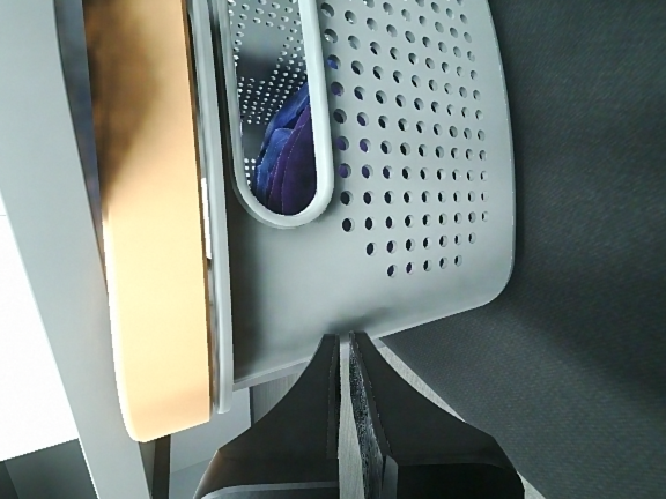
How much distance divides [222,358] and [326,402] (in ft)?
0.120

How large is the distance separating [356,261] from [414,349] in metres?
0.193

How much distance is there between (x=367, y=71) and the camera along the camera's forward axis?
0.120 meters

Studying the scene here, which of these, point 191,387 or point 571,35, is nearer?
point 191,387

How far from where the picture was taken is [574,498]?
0.162 m

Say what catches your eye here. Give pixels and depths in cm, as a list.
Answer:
- grey laundry basket (235, 308): 9.7 cm

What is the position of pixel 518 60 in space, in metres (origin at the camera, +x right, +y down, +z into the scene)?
(0.106, -0.107, 0.168)

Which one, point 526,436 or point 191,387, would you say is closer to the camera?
point 191,387

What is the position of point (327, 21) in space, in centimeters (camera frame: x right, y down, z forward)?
(-0.2, -8.6, 11.4)

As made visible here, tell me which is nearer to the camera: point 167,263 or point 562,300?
point 167,263

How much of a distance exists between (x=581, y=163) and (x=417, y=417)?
0.156m

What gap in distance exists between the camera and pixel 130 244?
7.6cm

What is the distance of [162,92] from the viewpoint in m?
0.079

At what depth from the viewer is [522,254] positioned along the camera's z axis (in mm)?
176

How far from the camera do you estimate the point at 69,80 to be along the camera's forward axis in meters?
0.090

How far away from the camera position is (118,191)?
0.075 metres

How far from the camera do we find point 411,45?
0.132 metres

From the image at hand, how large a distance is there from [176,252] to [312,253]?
0.044 meters
